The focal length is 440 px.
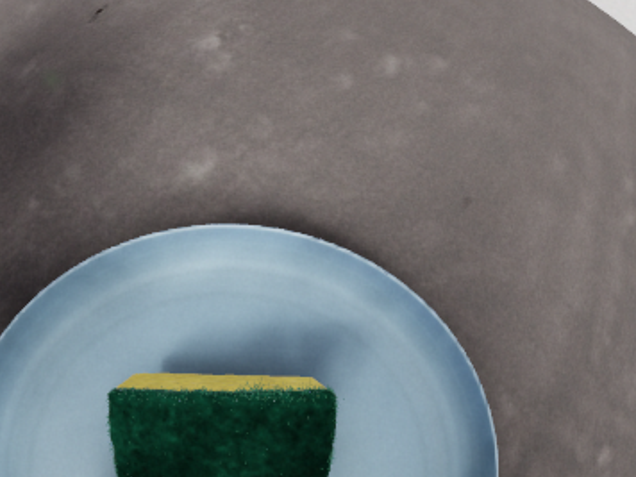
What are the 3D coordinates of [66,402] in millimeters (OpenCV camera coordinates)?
(-92, 65, 138)

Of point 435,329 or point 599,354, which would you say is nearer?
point 435,329

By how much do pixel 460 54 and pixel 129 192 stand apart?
20.7cm

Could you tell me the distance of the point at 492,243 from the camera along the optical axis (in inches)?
7.92

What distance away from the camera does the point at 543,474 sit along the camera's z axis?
16.8 cm

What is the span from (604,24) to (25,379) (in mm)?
481

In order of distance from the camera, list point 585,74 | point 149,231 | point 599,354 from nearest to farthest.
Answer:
1. point 149,231
2. point 599,354
3. point 585,74

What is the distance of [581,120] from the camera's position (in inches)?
9.75

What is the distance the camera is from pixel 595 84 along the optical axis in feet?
0.874

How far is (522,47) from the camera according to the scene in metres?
0.261

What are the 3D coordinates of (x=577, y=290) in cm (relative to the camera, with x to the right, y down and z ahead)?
(13.9, 2.8, 20.3)

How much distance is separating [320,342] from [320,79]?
13.2 centimetres

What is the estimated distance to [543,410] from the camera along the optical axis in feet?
0.584

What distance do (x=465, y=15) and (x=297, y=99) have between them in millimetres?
149

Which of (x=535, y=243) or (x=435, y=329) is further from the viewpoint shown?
(x=535, y=243)

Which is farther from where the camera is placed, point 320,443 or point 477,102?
point 477,102

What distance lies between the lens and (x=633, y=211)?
0.758 ft

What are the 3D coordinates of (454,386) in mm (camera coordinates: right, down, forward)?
(55, 57, 159)

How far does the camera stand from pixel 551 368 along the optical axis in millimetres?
185

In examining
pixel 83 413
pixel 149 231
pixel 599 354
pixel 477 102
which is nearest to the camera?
pixel 83 413

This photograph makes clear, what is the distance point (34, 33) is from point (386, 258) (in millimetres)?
234

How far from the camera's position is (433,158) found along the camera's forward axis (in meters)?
0.211

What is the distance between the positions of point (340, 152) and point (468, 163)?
0.069 meters
